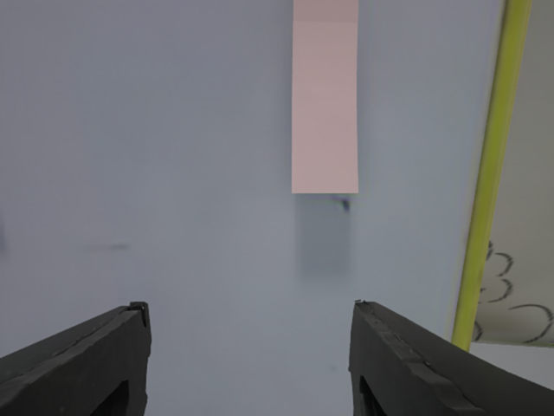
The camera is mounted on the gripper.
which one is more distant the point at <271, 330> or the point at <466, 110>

the point at <271, 330>

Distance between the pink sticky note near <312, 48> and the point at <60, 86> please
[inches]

around 3.4 inches

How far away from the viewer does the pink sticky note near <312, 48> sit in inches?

around 5.3 inches

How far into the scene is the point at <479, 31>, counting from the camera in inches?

around 5.2 inches

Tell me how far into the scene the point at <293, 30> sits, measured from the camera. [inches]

around 5.2 inches

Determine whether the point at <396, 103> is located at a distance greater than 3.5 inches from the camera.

yep

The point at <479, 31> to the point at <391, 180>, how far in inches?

around 2.1 inches

